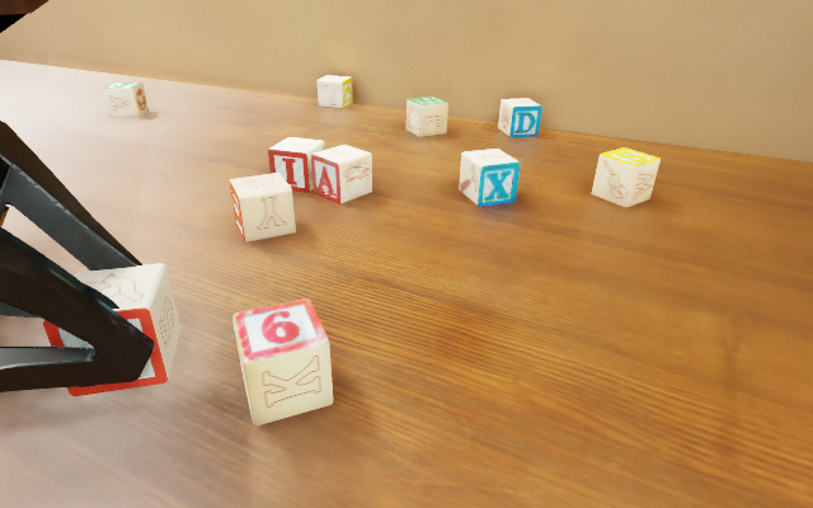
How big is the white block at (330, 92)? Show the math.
Real size ≈ 3.9 cm
Opposite edges: (317, 92), (351, 92)
Size in the image = 351 - 317 = 34 px
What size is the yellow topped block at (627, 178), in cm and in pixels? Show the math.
Real size ≈ 4.0 cm
Opposite edges: (597, 170), (653, 185)
Size in the image = √((653 - 597)² + (185 - 170)²) = 58 px
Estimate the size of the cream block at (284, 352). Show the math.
Real size ≈ 4.1 cm
Opposite edges: (274, 304), (297, 413)
Size in the image = √((297 - 274)² + (413 - 304)²) = 111 px
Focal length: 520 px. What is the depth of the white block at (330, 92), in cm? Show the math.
Distance from the camera = focal length · real size / size in the image = 520 · 3.9 / 34 = 59.6 cm
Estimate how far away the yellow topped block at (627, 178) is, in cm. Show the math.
Distance from the camera = focal length · real size / size in the image = 520 · 4.0 / 58 = 35.9 cm
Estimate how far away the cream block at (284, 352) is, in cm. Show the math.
Distance from the camera = focal length · real size / size in the image = 520 · 4.1 / 111 = 19.2 cm
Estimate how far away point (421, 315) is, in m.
0.24
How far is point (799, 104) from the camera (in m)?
0.44
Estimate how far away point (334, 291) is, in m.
0.26
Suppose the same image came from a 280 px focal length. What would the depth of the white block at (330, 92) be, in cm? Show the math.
Distance from the camera = focal length · real size / size in the image = 280 · 3.9 / 34 = 32.1 cm
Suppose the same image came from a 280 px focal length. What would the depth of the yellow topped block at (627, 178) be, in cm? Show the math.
Distance from the camera = focal length · real size / size in the image = 280 · 4.0 / 58 = 19.3 cm
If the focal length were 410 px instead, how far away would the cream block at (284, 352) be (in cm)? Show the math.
Distance from the camera = focal length · real size / size in the image = 410 · 4.1 / 111 = 15.1 cm
